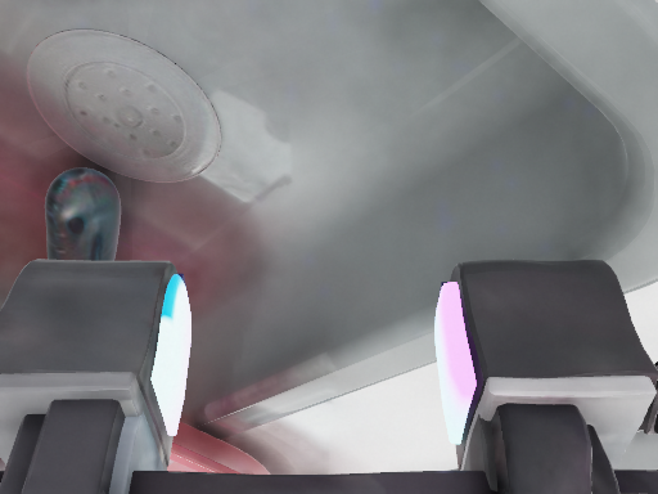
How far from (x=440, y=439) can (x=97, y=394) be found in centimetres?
15.3

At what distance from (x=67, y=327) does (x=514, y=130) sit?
115mm

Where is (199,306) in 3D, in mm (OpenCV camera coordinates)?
(-53, 25, 299)

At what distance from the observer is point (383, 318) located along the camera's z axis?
0.615 feet

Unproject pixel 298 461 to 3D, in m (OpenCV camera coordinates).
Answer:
(-0.012, 0.082, 0.277)

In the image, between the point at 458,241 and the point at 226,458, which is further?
the point at 226,458

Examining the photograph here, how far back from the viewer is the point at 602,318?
0.112m

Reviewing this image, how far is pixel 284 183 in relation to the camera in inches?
9.48

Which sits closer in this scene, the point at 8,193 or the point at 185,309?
the point at 185,309

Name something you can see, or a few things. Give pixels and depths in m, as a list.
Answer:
- dark teal capsule (93, 215): 0.242 m

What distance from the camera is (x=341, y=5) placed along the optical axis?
18.1 cm

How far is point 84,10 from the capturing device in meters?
0.201

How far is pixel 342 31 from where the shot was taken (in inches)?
7.38

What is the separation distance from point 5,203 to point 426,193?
0.589ft

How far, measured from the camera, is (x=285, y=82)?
20.6 centimetres

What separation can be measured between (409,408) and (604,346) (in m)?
0.118

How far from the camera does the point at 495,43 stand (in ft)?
0.588

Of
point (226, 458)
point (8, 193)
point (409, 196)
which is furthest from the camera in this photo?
point (8, 193)
